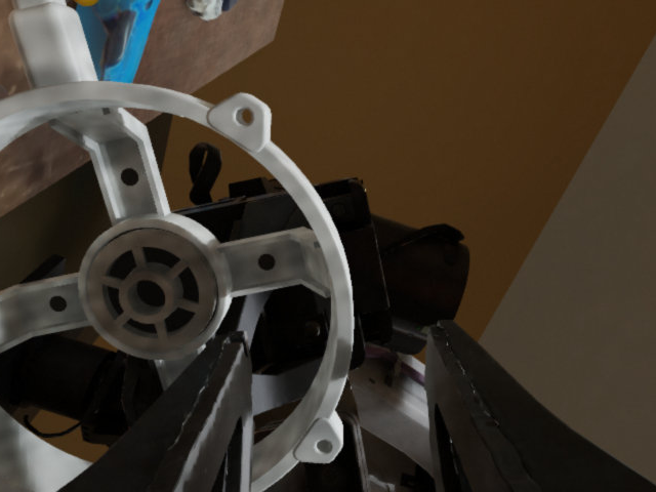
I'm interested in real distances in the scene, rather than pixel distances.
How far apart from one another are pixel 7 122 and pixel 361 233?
4.77 inches

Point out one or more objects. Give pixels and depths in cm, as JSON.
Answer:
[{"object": "white spoked wheel", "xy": [189, 283], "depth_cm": 12.6}]

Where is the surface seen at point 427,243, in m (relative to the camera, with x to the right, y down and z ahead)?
(0.051, -0.001, 0.289)

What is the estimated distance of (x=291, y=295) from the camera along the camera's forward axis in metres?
0.18

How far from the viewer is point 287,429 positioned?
4.68 inches

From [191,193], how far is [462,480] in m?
0.17

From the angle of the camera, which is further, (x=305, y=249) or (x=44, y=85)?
(x=305, y=249)

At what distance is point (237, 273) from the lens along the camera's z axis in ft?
0.43

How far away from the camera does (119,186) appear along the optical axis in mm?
126

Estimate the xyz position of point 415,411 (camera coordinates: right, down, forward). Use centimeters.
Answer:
(5.8, 11.0, 37.4)

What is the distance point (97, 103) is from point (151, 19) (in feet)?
1.41

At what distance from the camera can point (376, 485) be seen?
44.9 centimetres

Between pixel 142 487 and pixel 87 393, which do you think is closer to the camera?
pixel 142 487

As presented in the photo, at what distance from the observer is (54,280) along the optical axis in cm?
13.0

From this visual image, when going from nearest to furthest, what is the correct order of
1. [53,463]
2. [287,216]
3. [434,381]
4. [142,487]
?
[142,487], [434,381], [53,463], [287,216]

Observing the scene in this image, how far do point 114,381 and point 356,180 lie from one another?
0.34m

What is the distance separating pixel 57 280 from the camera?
0.425 feet

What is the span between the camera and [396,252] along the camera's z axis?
281 millimetres
